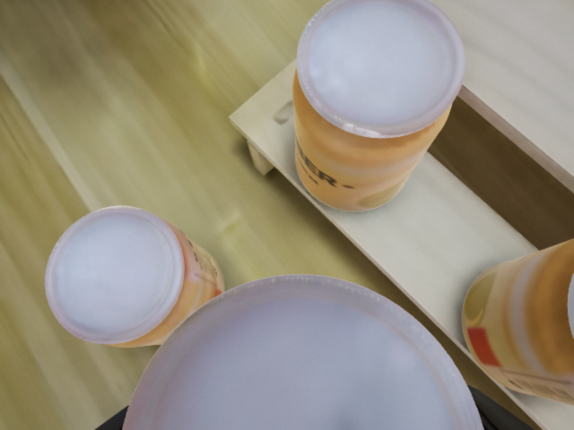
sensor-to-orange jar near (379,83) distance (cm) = 15.4
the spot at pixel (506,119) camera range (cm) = 18.2
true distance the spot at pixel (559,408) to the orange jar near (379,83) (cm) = 17.7
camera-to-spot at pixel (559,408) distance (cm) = 20.7
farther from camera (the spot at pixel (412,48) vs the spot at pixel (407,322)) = spot at pixel (412,48)
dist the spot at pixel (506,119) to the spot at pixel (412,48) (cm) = 5.6
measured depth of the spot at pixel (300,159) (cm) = 21.3
